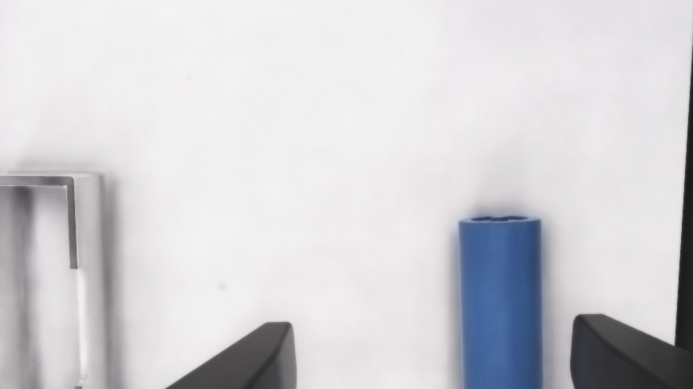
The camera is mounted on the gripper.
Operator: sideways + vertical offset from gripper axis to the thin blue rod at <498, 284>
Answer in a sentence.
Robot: Translate 0.5 inches right and 0.2 inches up.
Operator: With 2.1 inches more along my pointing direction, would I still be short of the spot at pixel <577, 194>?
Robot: No.
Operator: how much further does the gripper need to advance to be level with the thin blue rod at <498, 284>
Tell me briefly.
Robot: Something like 0.6 inches.
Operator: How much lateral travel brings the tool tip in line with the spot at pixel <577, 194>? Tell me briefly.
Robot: 1.1 inches right, more or less.
